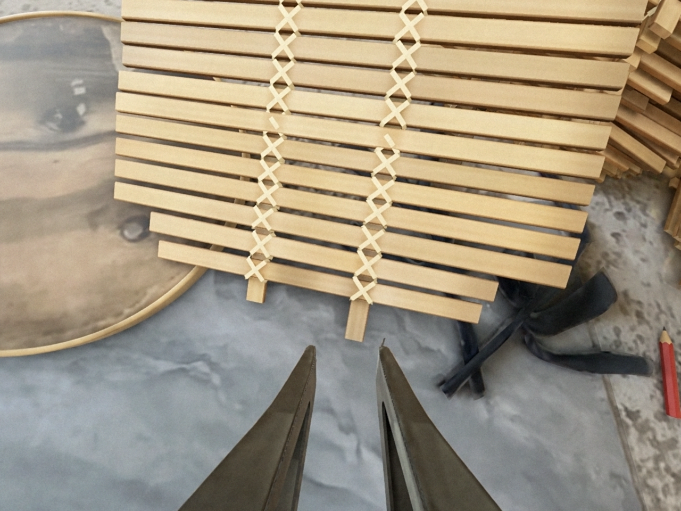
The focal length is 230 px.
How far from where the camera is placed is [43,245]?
0.175m

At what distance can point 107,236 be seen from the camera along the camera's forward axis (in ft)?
0.594

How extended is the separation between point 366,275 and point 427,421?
0.103 m

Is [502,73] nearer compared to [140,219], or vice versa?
[502,73]

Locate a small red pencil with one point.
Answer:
[672,388]

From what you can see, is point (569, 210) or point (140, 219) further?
point (140, 219)

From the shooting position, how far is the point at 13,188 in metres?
0.181

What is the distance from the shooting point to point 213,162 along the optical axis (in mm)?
163

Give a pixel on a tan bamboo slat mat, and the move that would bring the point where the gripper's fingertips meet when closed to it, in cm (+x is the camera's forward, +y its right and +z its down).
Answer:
[382,168], offset (5.0, 2.5, -10.1)

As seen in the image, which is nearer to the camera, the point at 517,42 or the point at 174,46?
the point at 517,42

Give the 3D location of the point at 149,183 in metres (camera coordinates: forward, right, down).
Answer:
(0.192, -0.162, -0.061)

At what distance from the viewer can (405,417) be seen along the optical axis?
0.061m

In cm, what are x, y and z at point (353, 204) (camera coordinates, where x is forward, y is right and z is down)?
(15.4, 0.9, -3.5)

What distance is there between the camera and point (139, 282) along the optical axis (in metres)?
0.177

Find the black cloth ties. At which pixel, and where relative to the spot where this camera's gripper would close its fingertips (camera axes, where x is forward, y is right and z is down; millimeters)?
(574, 314), offset (107, 211, 10)

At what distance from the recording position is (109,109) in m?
0.200

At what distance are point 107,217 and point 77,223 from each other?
0.022 metres

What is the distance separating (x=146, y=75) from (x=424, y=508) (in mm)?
265

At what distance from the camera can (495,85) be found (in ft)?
0.450

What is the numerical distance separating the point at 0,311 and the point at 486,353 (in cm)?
37.4
